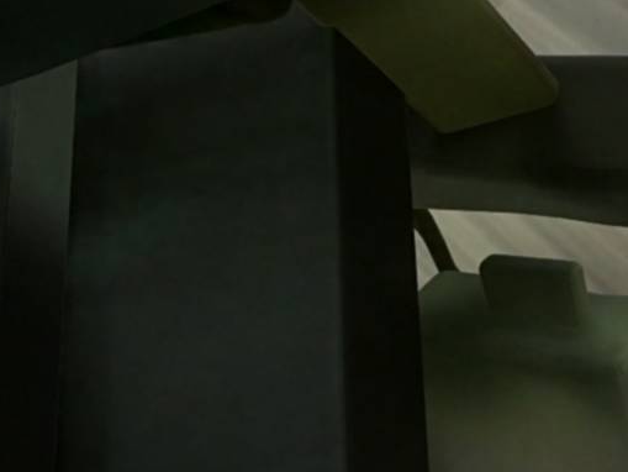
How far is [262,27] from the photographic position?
0.558 feet

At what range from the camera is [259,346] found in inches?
5.99

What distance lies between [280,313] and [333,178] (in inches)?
0.72

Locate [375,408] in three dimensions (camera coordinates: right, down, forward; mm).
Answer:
(8, 21, 149)

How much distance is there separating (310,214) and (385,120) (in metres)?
0.02

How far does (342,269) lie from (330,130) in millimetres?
20

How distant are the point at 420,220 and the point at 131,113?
0.15 metres

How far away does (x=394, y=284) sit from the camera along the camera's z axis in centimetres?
16.1

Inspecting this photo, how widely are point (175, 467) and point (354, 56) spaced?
0.197 ft

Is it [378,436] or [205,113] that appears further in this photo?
[205,113]

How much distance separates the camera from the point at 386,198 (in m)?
0.17

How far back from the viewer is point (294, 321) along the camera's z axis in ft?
0.49

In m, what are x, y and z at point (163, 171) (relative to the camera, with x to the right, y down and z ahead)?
(-0.021, -0.009, 0.171)

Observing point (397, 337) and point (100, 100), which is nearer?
point (397, 337)

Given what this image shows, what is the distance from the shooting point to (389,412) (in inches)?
5.97

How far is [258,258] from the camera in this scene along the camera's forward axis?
157 mm

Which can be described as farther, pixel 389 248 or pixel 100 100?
pixel 100 100

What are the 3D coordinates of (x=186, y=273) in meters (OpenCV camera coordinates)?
(-0.017, 0.005, 0.162)

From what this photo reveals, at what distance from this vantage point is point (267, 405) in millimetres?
148

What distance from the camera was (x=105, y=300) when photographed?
16.8 centimetres
